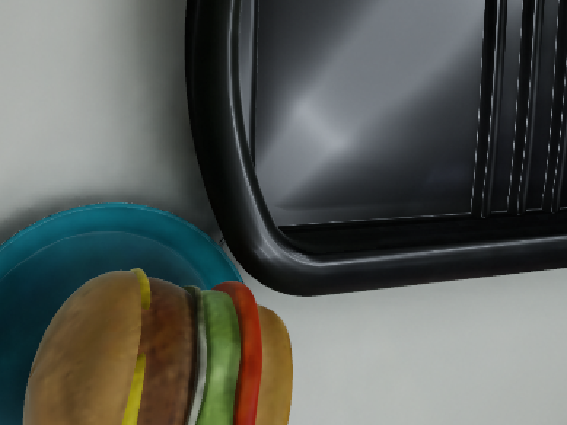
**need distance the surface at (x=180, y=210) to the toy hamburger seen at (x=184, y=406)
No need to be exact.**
8 cm

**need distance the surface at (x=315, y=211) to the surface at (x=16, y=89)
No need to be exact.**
11 cm

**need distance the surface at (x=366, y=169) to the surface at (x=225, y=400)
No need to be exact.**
12 cm

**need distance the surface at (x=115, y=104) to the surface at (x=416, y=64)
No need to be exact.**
11 cm

